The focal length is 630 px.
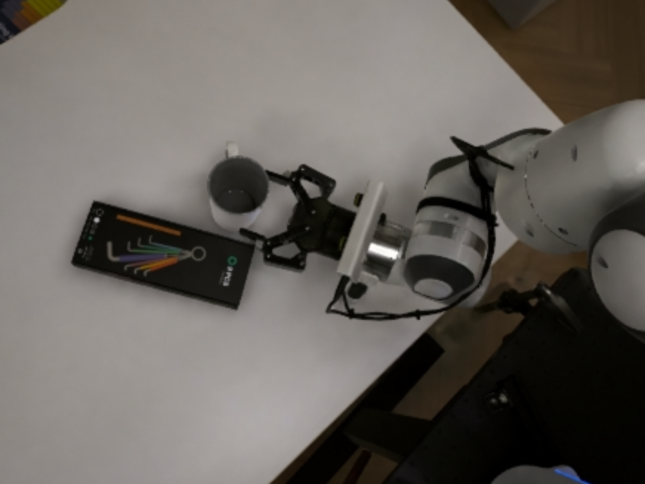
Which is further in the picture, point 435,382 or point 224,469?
point 435,382

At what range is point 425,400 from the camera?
1702mm

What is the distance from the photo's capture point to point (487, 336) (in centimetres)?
177.1

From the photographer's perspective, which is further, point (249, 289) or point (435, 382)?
point (435, 382)

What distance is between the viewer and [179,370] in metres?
0.911

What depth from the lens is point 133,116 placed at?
0.976m

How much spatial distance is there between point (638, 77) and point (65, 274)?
1897mm

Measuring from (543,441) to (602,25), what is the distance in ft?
5.397

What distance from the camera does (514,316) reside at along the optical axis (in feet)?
5.900

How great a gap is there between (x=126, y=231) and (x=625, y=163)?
670 millimetres

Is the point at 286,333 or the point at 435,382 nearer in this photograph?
the point at 286,333

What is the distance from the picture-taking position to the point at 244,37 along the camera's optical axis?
1037 mm

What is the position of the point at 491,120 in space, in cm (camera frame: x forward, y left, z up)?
(108.8, -29.2, 21.0)

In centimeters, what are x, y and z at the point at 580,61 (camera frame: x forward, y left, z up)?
(202.6, -83.1, 58.2)

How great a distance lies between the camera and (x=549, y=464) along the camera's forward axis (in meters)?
0.900

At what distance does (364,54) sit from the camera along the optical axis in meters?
1.071

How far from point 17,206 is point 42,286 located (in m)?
0.125
